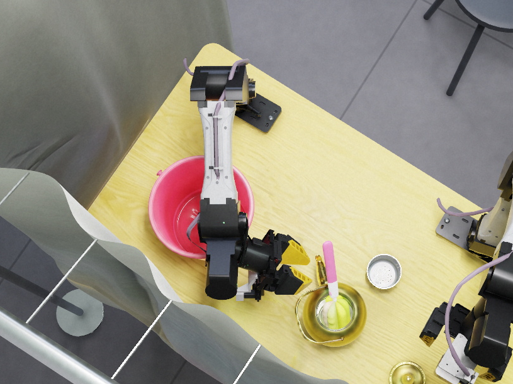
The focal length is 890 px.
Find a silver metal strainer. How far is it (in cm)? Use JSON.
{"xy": [381, 261], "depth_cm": 189.4}
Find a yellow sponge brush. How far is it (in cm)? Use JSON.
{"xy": [335, 315], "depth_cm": 178.2}
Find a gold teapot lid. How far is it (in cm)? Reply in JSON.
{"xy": [407, 383], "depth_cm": 180.0}
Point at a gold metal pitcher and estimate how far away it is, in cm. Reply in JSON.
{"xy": [355, 327], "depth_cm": 177.8}
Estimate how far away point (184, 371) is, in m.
2.575
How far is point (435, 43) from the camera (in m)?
2.821
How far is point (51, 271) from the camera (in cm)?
265.6
